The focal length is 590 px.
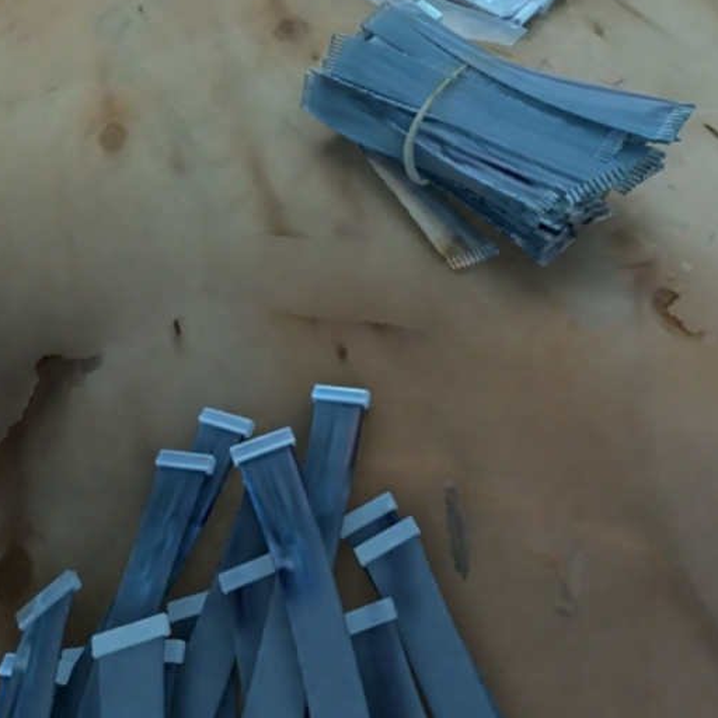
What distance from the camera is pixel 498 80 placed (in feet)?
0.474

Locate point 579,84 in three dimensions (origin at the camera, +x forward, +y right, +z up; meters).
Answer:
(0.140, 0.053, 0.066)

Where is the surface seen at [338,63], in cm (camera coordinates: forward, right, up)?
(16.3, -0.6, 8.4)

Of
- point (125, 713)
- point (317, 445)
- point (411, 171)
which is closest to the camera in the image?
point (125, 713)

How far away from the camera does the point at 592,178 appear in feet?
0.427

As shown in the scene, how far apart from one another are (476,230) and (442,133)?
0.029m

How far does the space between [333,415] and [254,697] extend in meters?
0.058

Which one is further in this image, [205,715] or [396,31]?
[396,31]

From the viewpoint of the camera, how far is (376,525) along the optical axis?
12.7cm

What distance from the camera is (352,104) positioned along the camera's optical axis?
6.57 inches

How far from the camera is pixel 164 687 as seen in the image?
0.366 ft

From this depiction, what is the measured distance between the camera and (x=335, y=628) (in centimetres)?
11.1

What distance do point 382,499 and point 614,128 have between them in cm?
9.5

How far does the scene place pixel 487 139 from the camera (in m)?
0.142

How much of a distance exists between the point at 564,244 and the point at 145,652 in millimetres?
128

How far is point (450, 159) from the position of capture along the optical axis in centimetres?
15.1

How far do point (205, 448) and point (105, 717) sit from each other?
0.055 m

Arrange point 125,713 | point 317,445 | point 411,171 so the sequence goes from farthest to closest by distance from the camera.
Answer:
point 411,171 → point 317,445 → point 125,713

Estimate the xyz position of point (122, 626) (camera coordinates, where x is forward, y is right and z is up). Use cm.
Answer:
(11.1, -4.4, -5.0)

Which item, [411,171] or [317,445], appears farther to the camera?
[411,171]

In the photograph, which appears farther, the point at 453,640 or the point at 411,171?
the point at 411,171

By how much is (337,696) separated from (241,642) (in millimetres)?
21

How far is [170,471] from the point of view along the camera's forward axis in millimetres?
134
